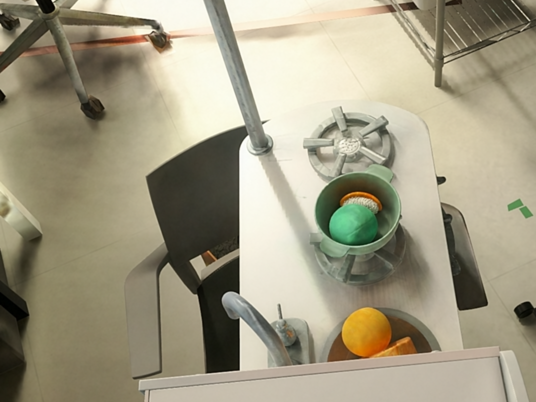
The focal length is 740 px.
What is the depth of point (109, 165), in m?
2.33
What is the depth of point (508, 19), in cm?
247.1
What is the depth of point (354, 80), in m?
2.41
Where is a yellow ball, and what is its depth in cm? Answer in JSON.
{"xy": [375, 331], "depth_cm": 94.8}
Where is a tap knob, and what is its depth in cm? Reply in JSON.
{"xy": [288, 333], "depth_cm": 96.1}
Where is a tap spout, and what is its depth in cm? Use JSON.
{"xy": [260, 326], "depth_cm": 85.2}
